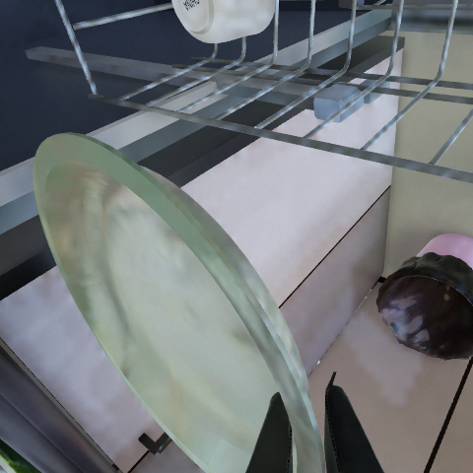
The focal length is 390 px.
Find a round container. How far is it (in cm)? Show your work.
Pixel: (435, 292)
Edge pixels: (431, 356), (437, 235)
Span in pixels = √((437 - 431)² + (356 - 235)²) = 121 px
True span ≈ 28.2 cm
Depth = focal length × true span / span in pixels = 390 × 28.2 / 121 = 90.9 cm
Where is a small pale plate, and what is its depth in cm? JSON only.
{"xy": [176, 287], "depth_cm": 12.3}
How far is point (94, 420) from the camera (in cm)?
41.1
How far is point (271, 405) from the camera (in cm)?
9.2
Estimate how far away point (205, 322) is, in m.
0.120
